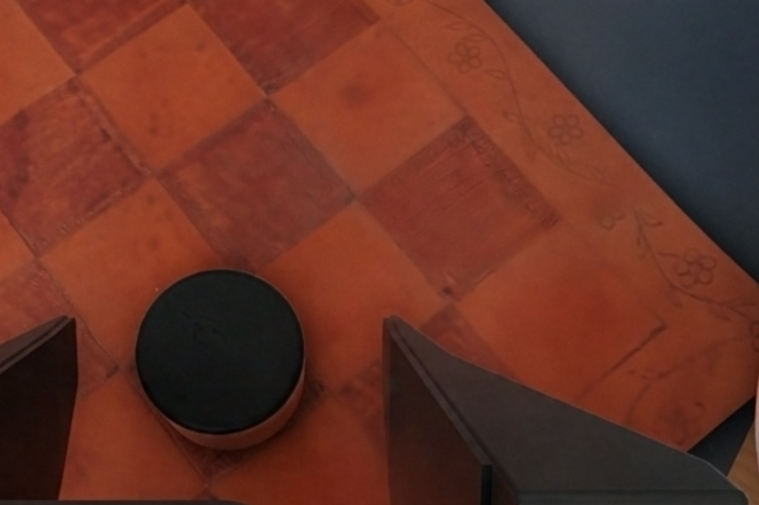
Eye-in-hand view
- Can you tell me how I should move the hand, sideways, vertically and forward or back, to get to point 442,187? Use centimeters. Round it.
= right: 4, up: 2, forward: 4
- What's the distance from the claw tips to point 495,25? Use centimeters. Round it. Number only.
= 10
